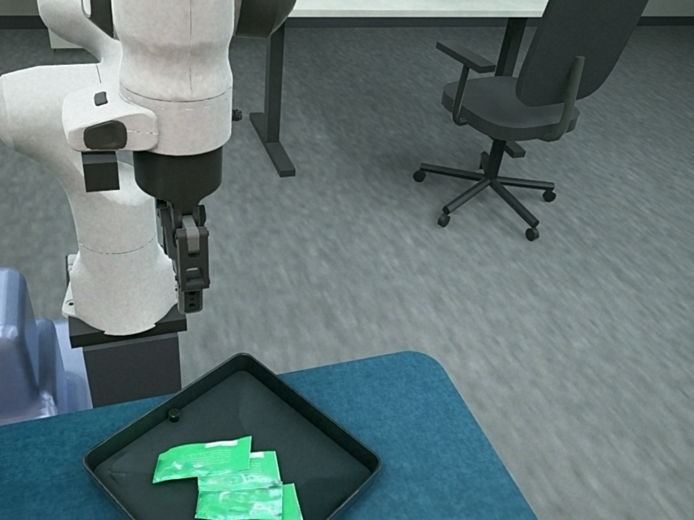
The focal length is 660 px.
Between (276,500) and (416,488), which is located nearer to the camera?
(276,500)

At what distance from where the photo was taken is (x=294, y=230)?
2.58m

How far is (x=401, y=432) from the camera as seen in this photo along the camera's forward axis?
3.020 feet

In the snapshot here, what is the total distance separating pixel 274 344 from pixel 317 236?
62.7cm

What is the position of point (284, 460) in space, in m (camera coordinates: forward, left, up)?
(0.861, 0.081, -0.263)

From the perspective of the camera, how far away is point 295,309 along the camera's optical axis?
2211 millimetres

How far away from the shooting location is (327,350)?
2070 millimetres

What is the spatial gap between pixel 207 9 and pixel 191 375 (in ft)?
5.23

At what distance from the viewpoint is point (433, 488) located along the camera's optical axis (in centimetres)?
85.3

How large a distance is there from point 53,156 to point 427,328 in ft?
5.16

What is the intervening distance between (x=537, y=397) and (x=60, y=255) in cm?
166.9

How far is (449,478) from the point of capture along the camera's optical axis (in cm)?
86.8

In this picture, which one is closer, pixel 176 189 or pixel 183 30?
pixel 183 30

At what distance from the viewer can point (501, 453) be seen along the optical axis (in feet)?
5.96

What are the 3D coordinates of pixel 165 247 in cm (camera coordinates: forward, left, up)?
(67.1, 18.5, 1.3)

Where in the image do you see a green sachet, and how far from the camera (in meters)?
(200, 453), 0.841 meters

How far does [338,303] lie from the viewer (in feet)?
7.40

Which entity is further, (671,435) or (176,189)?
(671,435)
